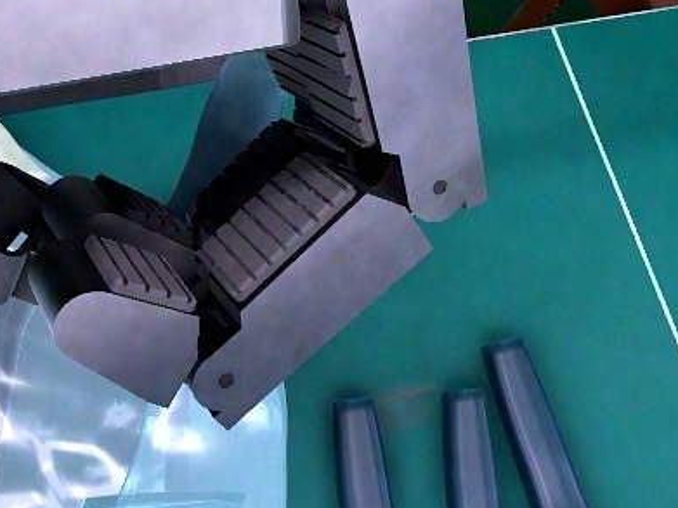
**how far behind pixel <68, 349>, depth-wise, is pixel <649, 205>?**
I'd say 11.8 inches.

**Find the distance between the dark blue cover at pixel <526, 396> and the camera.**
15.3 inches.

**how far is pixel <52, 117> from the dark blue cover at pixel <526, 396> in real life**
9.7 inches

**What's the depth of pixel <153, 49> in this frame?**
4.9 inches, roughly.

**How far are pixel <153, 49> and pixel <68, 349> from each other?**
My estimate is 2.0 inches.

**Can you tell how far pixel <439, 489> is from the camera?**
14.9 inches from the camera.

